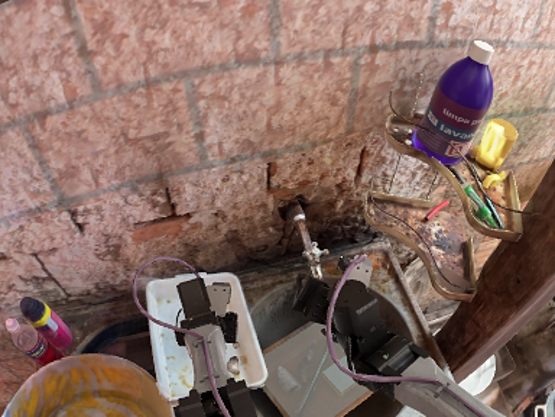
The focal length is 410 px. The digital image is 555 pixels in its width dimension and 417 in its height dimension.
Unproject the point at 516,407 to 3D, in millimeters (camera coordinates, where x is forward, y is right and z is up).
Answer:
(1776, 1332, -1062)

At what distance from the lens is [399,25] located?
63.7cm

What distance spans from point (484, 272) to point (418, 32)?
0.48 meters

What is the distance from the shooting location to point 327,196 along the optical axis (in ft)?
3.03

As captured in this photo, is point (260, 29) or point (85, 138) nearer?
point (260, 29)

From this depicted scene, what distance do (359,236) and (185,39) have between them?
0.71 m

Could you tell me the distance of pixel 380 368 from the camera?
0.50m

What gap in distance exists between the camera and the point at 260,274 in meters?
1.04

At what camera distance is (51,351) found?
2.691 ft

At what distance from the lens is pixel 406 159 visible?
0.90m

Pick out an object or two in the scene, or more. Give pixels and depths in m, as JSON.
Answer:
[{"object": "pink bottle", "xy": [42, 326], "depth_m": 0.799}, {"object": "corner shelf", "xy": [508, 188], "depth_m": 0.691}]

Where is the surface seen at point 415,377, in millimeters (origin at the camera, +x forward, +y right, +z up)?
(466, 178, -212)

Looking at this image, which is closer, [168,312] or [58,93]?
[58,93]

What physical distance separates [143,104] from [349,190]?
1.648ft

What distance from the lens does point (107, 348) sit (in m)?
0.96

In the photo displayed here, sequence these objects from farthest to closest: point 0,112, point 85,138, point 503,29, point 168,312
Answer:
point 168,312 > point 503,29 > point 85,138 > point 0,112

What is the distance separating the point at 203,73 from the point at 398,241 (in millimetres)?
780

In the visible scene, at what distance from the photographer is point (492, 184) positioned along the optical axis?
69.5cm
